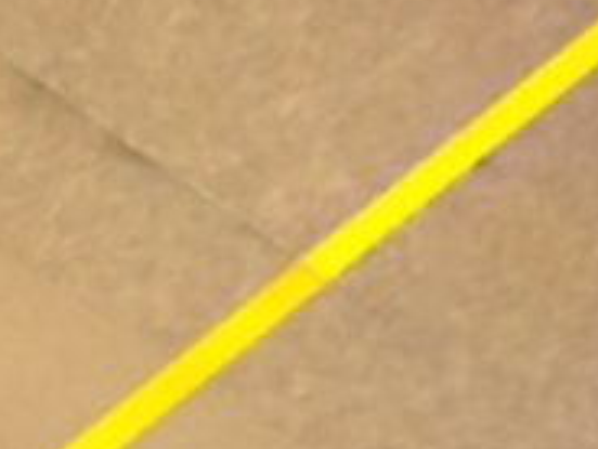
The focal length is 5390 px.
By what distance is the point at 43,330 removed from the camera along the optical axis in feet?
18.658

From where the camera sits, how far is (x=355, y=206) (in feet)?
19.168

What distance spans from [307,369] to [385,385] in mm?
84

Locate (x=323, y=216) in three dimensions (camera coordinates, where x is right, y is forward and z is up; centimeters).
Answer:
(2.6, 582.9, 0.9)

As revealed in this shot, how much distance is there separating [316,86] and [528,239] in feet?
1.031

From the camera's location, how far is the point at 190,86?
5.950m

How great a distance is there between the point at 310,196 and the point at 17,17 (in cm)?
41.3

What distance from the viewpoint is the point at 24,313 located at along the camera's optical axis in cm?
570.1

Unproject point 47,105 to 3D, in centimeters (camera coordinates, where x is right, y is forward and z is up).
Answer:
(-27.6, 591.4, 13.0)

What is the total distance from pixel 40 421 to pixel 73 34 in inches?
22.54

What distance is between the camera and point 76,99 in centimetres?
592.4

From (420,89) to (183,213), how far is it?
33.1 centimetres

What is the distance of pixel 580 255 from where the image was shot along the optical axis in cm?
581.7

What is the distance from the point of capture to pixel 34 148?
5.868m

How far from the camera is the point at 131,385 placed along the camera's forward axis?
18.513 feet

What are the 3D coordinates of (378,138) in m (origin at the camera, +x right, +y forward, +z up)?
(0.087, 5.916, 0.094)

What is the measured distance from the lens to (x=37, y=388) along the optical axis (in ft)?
18.471

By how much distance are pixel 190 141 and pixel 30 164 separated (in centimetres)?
17.9
